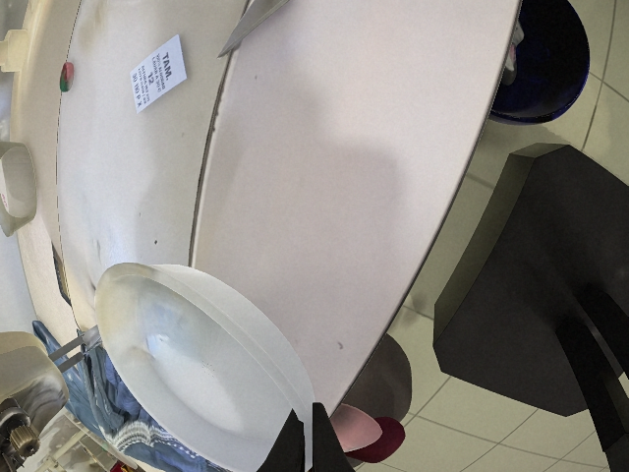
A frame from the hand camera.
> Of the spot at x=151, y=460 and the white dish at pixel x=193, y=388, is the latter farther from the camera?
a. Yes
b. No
b
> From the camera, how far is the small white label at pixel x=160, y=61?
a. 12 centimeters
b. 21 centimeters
a
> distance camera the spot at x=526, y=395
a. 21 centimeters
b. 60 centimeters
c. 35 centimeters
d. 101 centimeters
b
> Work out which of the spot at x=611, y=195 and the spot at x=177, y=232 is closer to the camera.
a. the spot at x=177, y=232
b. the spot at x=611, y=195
a
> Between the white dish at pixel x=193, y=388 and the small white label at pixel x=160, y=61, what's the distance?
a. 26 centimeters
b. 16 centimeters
b
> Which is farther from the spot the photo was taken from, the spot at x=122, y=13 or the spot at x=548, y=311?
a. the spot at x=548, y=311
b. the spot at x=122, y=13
a
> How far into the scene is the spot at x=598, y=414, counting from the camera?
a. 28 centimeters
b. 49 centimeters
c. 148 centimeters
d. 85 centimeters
a
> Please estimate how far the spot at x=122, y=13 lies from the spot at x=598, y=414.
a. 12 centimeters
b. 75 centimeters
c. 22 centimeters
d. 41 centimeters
b
